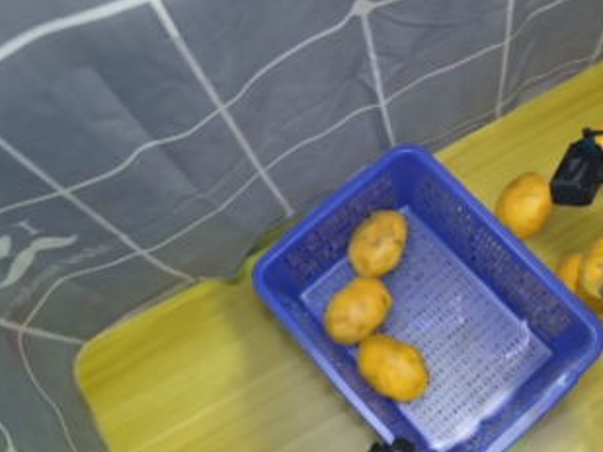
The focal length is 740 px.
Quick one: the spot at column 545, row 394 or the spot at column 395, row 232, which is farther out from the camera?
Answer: the spot at column 395, row 232
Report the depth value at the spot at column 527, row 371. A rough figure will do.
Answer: 0.87 m
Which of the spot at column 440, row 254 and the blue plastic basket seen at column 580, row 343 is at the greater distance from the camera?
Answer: the spot at column 440, row 254
